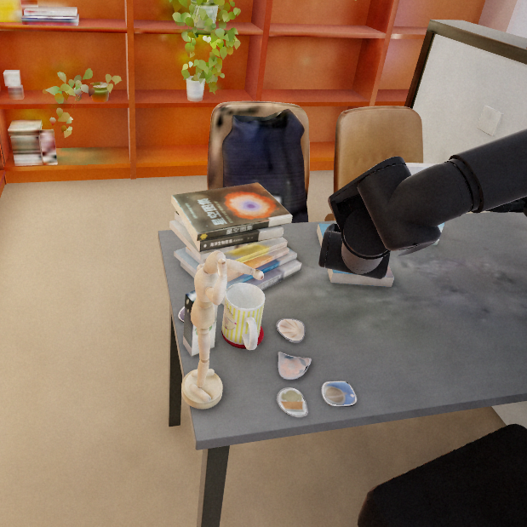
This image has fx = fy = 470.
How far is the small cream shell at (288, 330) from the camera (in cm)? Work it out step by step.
Real size ≈ 5.9 cm
Opposite edges: (277, 330), (305, 330)
Apparent size = 305 - 277 = 28 px
Depth = focal length · real size / apparent size = 470 · 5.9 / 28 = 99.0 cm
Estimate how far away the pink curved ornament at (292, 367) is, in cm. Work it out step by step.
Real size ≈ 5.3 cm
Opposite edges: (278, 364), (306, 370)
Apparent size = √((306 - 278)² + (370 - 364)²) = 29 px
Depth = focal length · real size / apparent size = 470 · 5.3 / 29 = 85.9 cm
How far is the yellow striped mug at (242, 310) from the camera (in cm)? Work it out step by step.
Real size ≈ 12.0 cm
Opposite edges: (237, 343), (247, 283)
Apparent size = √((247 - 237)² + (343 - 283)²) = 61 px
Depth = focal length · real size / apparent size = 470 · 12.0 / 61 = 92.5 cm
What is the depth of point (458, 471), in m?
1.248
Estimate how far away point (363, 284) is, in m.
1.130
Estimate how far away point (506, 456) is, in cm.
129.0
